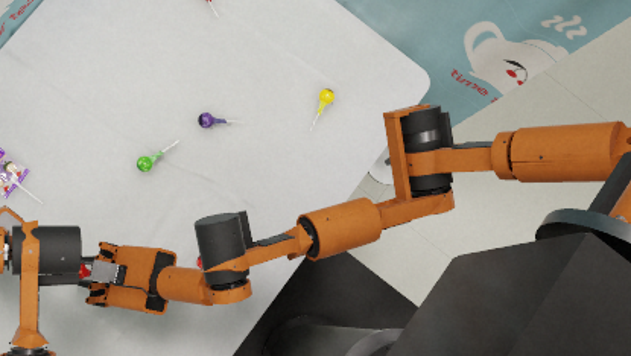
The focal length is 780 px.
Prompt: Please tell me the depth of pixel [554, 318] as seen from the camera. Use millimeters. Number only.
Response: 580

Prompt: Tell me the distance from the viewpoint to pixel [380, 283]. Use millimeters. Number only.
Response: 1631

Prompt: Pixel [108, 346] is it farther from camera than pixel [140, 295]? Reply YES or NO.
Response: YES

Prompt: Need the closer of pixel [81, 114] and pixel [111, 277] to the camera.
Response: pixel [111, 277]

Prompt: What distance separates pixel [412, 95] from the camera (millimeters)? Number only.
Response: 1357

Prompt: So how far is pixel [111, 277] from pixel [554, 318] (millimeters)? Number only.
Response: 631

